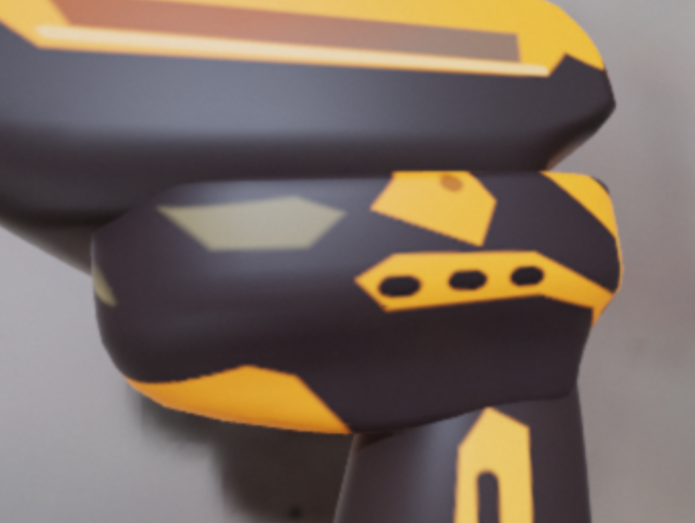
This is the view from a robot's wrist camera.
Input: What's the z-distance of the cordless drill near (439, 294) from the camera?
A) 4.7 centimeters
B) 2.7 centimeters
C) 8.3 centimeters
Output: C
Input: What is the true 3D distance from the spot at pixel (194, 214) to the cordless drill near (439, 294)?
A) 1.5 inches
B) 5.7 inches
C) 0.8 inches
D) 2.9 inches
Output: A
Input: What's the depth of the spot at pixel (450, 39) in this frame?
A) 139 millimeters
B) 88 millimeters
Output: B
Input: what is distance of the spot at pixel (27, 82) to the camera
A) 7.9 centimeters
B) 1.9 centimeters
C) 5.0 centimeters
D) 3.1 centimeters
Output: A
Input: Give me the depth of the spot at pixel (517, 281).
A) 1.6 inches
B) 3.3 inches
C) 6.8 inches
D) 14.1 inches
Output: B
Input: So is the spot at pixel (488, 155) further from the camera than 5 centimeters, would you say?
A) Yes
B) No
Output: A
